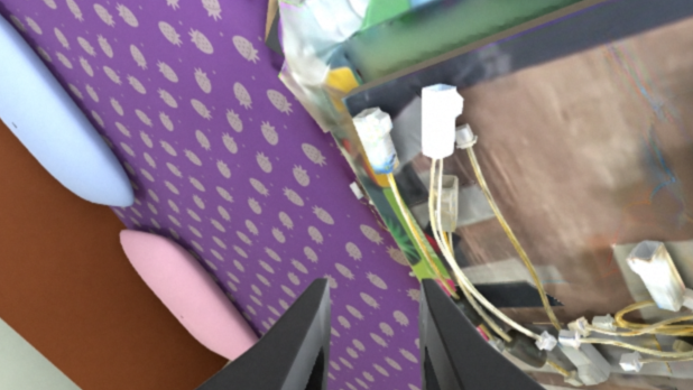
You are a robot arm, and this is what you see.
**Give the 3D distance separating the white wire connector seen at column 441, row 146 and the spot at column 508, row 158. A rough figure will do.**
3 cm

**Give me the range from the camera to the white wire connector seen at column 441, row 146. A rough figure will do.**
18 cm

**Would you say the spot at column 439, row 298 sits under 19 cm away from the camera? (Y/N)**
Y

